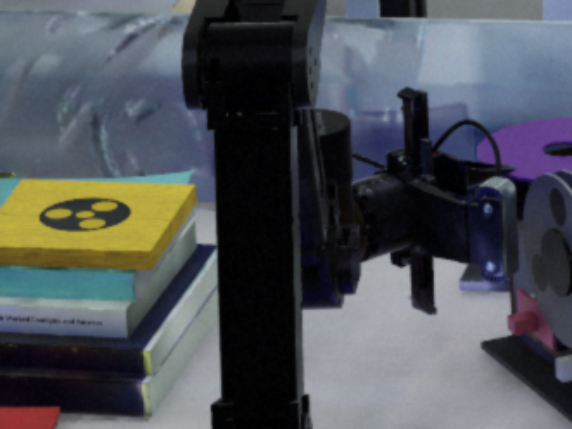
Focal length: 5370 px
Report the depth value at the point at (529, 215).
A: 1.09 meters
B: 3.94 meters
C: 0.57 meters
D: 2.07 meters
B: 3.94 meters
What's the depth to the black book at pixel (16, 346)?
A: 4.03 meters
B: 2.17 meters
A: 4.03 meters
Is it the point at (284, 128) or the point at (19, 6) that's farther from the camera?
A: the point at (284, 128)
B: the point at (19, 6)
B: the point at (19, 6)
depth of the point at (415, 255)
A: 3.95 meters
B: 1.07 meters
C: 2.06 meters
A: 3.95 meters
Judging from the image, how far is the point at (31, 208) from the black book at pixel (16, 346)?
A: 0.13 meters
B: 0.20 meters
A: 0.13 meters
